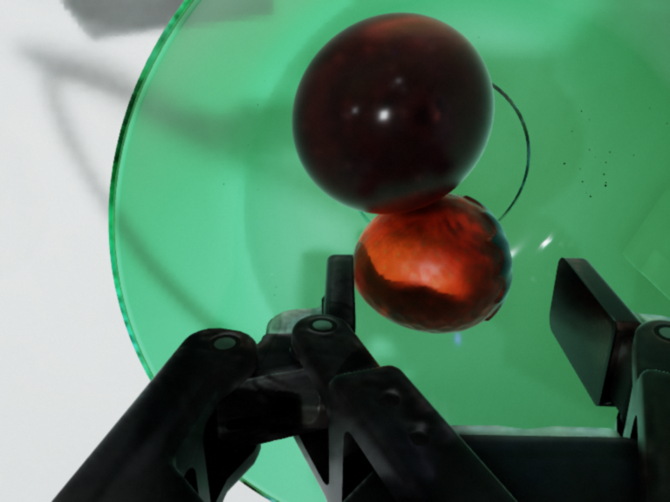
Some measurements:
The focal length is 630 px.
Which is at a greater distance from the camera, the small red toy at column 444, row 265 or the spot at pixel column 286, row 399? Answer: The small red toy at column 444, row 265.
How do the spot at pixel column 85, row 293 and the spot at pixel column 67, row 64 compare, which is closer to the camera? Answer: The spot at pixel column 67, row 64.
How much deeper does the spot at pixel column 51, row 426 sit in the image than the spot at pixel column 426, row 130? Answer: 10.2 centimetres.
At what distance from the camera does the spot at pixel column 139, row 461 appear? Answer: 8.9 centimetres.
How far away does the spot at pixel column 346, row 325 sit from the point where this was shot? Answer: 12.5 centimetres.
